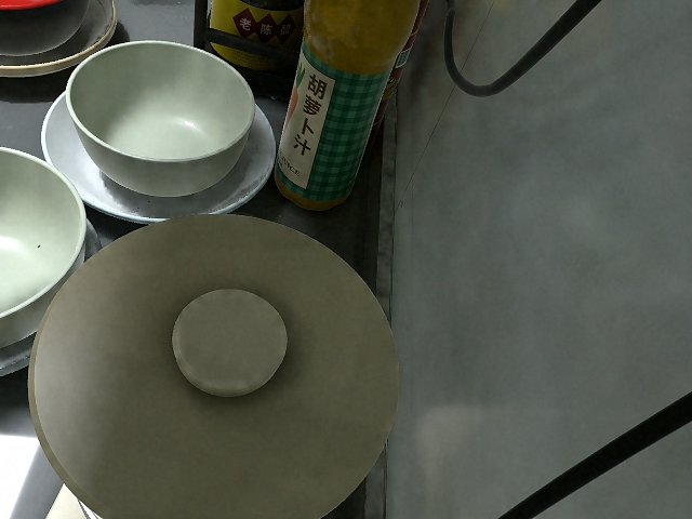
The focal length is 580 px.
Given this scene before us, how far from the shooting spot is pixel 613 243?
18.3cm

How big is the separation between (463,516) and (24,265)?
0.364 m

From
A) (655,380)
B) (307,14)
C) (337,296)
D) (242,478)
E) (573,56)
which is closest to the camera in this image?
(655,380)

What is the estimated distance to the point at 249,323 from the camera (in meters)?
0.234

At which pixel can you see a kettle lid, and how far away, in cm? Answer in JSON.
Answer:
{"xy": [301, 391], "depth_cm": 23.5}

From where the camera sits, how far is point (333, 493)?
0.216 meters

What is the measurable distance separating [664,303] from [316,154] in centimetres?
36.9

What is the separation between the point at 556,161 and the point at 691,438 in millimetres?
125

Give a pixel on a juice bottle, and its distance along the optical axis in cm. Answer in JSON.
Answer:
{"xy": [333, 72], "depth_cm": 42.9}

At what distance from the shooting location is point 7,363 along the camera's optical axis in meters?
0.387

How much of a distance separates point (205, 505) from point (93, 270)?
0.357 ft

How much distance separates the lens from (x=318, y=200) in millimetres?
536

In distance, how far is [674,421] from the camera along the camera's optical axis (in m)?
0.134

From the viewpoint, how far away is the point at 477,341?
0.274m

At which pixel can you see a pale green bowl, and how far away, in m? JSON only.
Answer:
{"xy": [160, 103], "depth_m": 0.554}

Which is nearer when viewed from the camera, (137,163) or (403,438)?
(403,438)

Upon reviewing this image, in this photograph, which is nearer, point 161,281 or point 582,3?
point 582,3

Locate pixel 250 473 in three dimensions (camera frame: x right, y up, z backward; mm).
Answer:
(-35, -78, -212)

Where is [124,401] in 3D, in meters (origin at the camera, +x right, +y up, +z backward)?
(-0.083, -0.053, -0.217)

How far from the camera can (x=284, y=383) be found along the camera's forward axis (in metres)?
0.236
